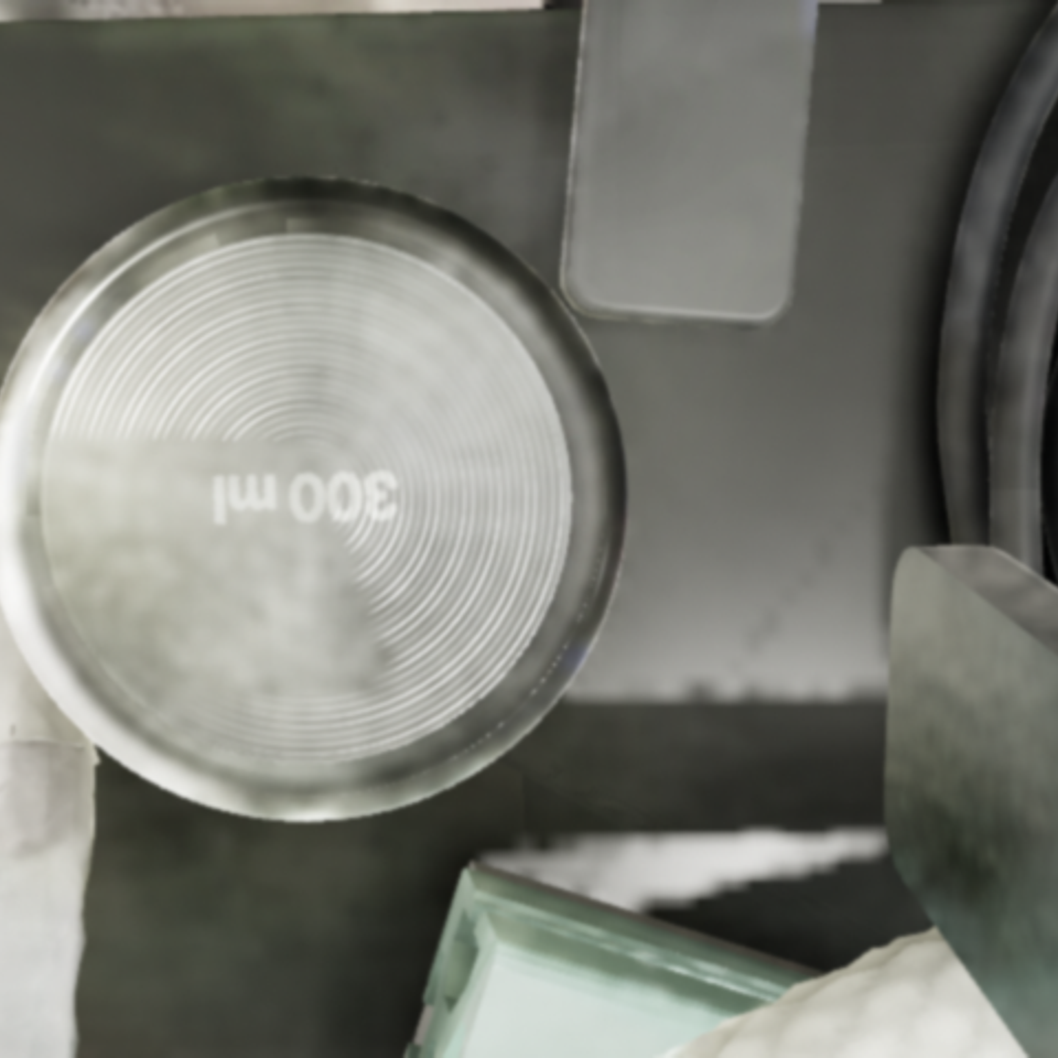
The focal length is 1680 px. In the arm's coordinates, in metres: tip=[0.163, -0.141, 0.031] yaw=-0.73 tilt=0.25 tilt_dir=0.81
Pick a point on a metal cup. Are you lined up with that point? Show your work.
Metal cup: at (347, 558)
Spot straight below the gripper: (321, 650)
Gap right in the image ≈ 0.003 m
Gap up in the image ≈ 0.008 m
Image right, in the arm's axes = (cos(yaw), sin(yaw)) = (cos(-0.73), sin(-0.73)) = (0.745, -0.667)
Image up, in the arm's axes = (-sin(yaw), cos(yaw)) = (0.667, 0.745)
Move = gap right × image right + gap up × image up = 0.003 × (0.745, -0.667) + 0.008 × (0.667, 0.745) = (0.008, 0.004) m
Target = tip + move = (0.163, -0.141) + (0.008, 0.004) = (0.171, -0.137) m
Distance to move = √(0.008² + 0.004²) = 0.009 m
Lined up (within 0.02 m)? 0.009 < 0.02, so yes
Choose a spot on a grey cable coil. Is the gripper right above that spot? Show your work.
Grey cable coil: at (1028, 483)
Spot straight below the gripper: (321, 650)
Gap right in the image ≈ 0.084 m
Gap up in the image ≈ 0.017 m
Image right, in the arm's axes = (cos(yaw), sin(yaw)) = (cos(-0.73), sin(-0.73)) = (0.745, -0.667)
Image up, in the arm's axes = (-sin(yaw), cos(yaw)) = (0.667, 0.745)
Move = gap right × image right + gap up × image up = 0.084 × (0.745, -0.667) + 0.017 × (0.667, 0.745) = (0.074, -0.043) m
Target = tip + move = (0.163, -0.141) + (0.074, -0.043) = (0.237, -0.184) m
Distance to move = √(0.074² + (-0.043)²) = 0.086 m
Lined up (within 0.02 m)? 0.086 ≥ 0.02, so no
